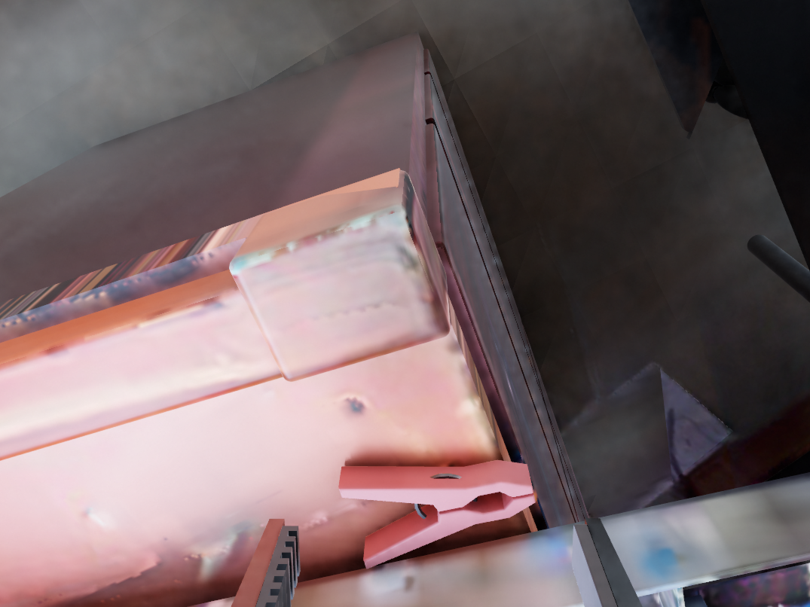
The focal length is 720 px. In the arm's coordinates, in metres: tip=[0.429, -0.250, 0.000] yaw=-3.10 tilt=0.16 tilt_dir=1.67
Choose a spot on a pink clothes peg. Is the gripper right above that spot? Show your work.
Pink clothes peg: pixel (504, 488)
Spot straight below the gripper: (432, 450)
Gap right in the image ≈ 0.020 m
Gap up in the image ≈ -0.005 m
Image right, in the arm's axes = (cos(yaw), sin(yaw)) = (cos(-3.10), sin(-3.10)) = (-0.999, -0.042)
Image up, in the arm's axes = (-sin(yaw), cos(yaw)) = (0.042, -0.999)
Move = gap right * image right + gap up * image up = 0.020 * (-0.999, -0.042) + (-0.005) * (0.042, -0.999) = (-0.020, 0.004) m
Goal = tip + move = (0.429, -0.250) + (-0.020, 0.004) = (0.409, -0.246) m
Length of the move = sqrt((-0.020)^2 + 0.004^2) = 0.02040 m
Lined up (within 0.02 m)? 0.02040 >= 0.02, so no
